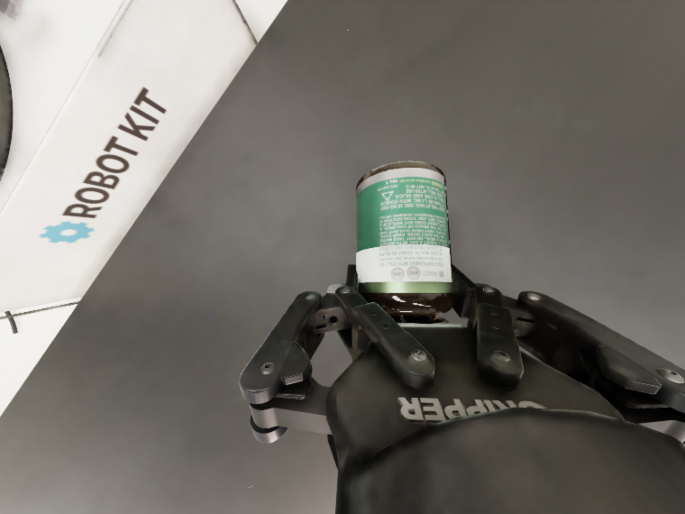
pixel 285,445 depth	26.4 cm
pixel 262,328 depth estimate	25.8 cm
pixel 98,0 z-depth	16.3 cm
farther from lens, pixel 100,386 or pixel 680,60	pixel 100,386
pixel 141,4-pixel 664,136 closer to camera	pixel 141,4
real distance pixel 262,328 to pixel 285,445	14.6 cm
